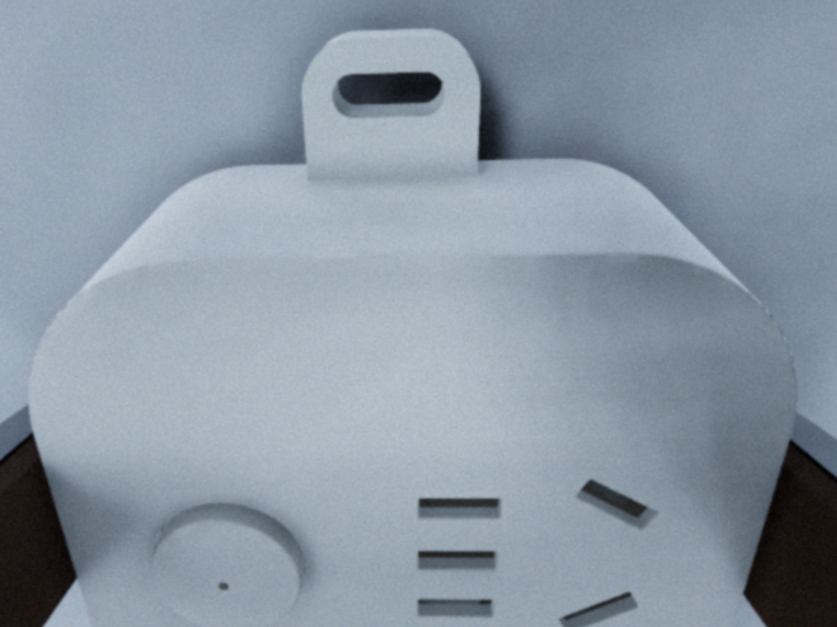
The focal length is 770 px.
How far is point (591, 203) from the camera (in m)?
0.070
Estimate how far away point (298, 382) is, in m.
0.065
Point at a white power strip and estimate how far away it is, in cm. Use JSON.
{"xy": [523, 402], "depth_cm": 6.6}
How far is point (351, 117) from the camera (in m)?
0.077
